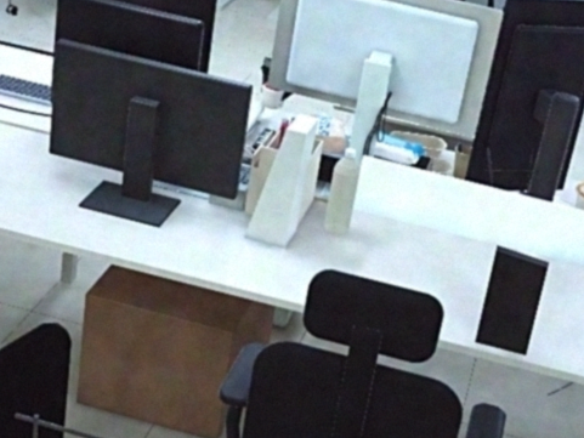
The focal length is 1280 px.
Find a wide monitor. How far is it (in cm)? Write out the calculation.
Location: (386, 28)
Endpoints: (272, 53), (483, 102)
Apparent span = sqrt((483 - 272)**2 + (102 - 53)**2) = 217 px
Actual span ~ 64.8 cm
Distance = focal length * actual span / apparent span = 1280 * 64.8 / 217 = 382.2 cm
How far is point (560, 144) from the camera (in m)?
3.727
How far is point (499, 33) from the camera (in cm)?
366.0
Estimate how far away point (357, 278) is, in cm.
261.0
